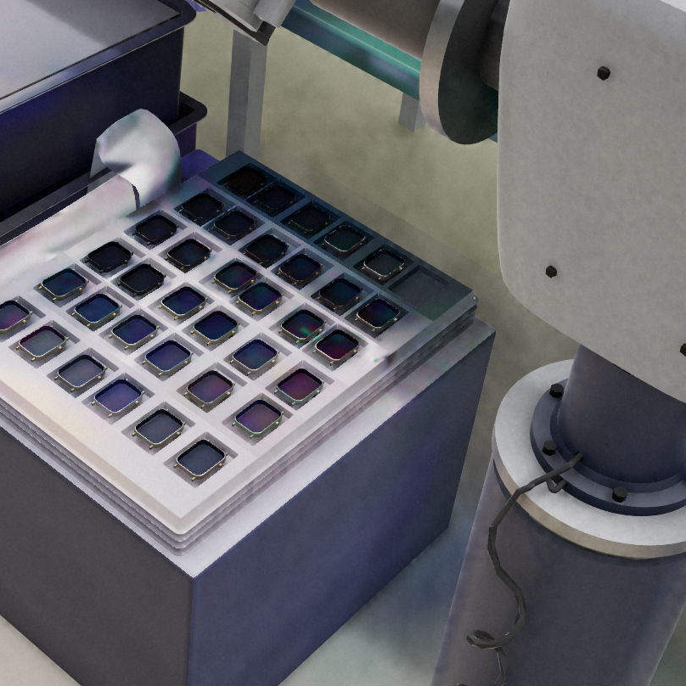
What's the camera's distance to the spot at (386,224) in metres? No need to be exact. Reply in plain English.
I'd say 2.5 m.

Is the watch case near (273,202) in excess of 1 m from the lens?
Yes.

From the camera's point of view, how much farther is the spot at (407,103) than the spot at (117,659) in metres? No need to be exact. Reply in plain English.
Close to 1.1 m.

